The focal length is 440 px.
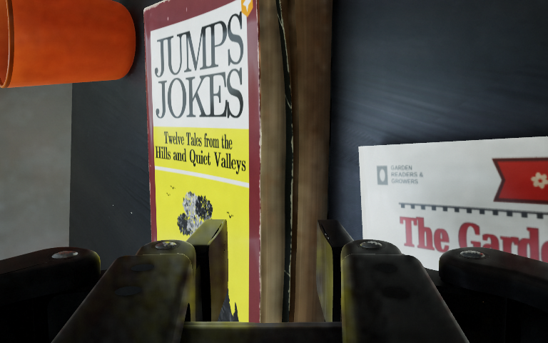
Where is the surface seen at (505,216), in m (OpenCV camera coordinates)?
(0.064, 0.012, 0.120)

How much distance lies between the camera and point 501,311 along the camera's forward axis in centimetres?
8.0

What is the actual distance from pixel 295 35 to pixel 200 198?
0.291 feet

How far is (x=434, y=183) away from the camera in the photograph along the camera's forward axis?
0.447 ft

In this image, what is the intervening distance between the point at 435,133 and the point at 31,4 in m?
0.25

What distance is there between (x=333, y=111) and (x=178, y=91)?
3.26 inches

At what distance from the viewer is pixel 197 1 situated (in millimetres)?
199

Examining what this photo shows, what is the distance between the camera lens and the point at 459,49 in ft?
0.46

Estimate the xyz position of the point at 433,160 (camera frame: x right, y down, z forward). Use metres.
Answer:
(0.049, -0.003, 0.136)

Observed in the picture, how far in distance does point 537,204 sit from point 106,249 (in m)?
0.38

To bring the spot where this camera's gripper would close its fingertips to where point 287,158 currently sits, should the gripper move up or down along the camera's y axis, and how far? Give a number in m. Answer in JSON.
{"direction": "up", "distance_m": 0.030}

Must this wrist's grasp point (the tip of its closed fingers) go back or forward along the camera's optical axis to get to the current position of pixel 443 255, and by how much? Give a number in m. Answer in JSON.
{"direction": "back", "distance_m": 0.050}

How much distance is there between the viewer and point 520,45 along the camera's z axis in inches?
4.93

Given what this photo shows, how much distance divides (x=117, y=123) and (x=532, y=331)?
34.6 cm

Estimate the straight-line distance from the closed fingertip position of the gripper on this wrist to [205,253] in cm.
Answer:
4.1

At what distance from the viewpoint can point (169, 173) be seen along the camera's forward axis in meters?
0.23

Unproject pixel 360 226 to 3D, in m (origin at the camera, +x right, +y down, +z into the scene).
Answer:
(0.035, 0.022, 0.175)

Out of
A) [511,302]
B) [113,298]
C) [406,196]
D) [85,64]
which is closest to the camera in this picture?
[113,298]

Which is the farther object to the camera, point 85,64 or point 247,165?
point 85,64

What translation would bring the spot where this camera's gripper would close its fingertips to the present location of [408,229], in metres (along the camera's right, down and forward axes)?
(0.046, -0.006, 0.009)

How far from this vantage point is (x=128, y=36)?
31.3 cm

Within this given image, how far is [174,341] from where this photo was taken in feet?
0.14

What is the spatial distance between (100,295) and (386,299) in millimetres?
33

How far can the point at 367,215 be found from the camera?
0.16 meters

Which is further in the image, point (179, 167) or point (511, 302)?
point (179, 167)

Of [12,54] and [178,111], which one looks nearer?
[178,111]

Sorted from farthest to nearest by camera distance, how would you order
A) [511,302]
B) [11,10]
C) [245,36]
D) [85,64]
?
[85,64], [11,10], [245,36], [511,302]
